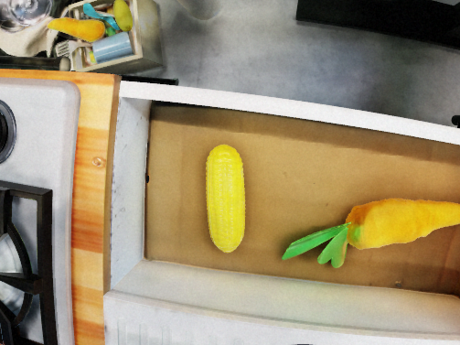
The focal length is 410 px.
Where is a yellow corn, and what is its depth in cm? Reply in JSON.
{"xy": [218, 187], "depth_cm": 32.9}
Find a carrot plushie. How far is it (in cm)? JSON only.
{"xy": [419, 215], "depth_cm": 33.2}
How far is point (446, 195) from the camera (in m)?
0.361
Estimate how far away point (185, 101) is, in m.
0.274
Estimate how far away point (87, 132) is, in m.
0.264
